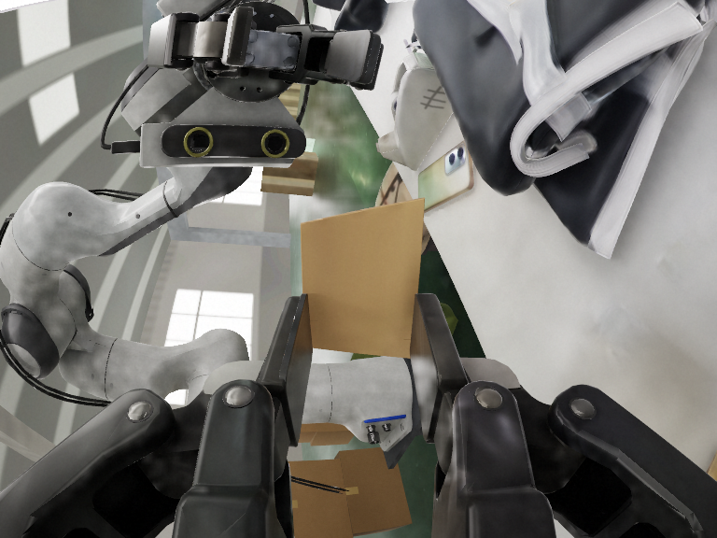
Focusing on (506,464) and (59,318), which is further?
(59,318)

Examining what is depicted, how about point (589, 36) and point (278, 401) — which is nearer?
point (278, 401)

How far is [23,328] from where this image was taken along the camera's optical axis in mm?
292

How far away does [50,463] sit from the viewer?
0.03m

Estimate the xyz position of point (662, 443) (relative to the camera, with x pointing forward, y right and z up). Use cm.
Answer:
(3.7, 5.3, -3.0)

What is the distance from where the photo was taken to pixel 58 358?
0.35 m

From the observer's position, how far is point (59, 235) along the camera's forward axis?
0.958 ft

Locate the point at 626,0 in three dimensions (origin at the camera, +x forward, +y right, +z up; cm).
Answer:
(12.6, 18.1, 18.1)

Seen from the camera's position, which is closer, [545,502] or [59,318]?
[545,502]

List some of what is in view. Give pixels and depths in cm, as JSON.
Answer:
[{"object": "tan rectangular card", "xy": [362, 278], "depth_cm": 9.2}]

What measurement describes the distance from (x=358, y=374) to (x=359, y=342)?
1.646ft

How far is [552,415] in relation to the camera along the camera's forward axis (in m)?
0.05

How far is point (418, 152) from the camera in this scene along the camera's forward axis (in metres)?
0.59

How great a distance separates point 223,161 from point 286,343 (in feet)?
0.75

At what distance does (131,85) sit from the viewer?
8.42 inches

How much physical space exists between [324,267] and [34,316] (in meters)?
0.48

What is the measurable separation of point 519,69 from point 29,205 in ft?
1.75

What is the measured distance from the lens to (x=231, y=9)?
0.549 ft
